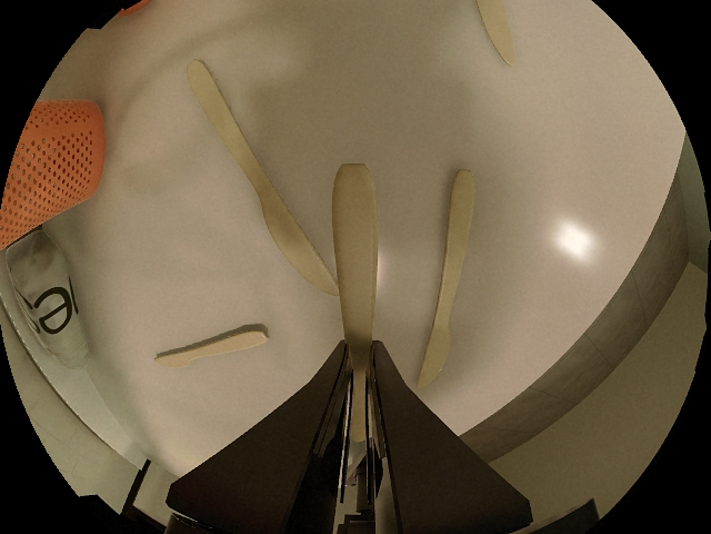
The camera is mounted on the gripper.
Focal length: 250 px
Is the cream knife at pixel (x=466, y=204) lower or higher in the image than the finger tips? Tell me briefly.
The cream knife at pixel (x=466, y=204) is higher in the image.
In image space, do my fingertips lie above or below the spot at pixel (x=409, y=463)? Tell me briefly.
In the image, the fingertips are above the spot at pixel (x=409, y=463).
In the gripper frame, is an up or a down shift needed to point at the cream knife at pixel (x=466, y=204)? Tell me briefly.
It's up in the gripper's frame.
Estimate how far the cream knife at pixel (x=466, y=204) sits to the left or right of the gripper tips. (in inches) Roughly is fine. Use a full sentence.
The off-center distance of the cream knife at pixel (x=466, y=204) from the gripper centerline is 2in right.
